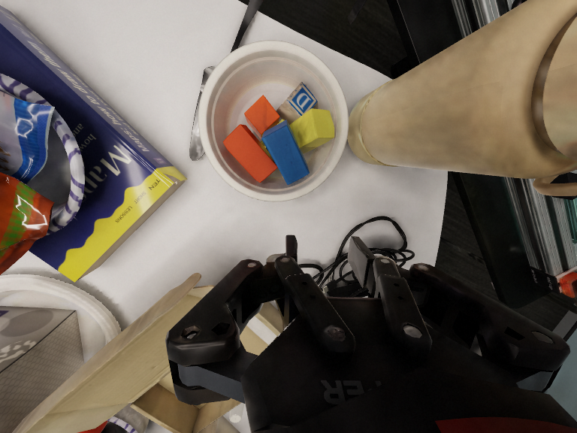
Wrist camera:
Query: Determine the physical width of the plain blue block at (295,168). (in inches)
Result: About 1.2 inches.
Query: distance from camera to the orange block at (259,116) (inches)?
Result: About 9.5 inches.
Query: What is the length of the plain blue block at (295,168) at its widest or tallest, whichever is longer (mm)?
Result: About 63 millimetres.
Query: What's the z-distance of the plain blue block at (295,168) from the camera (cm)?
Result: About 24.4 centimetres.
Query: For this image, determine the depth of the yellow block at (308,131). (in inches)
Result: About 9.0 inches.
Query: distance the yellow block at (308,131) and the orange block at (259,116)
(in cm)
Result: About 5.8 centimetres.
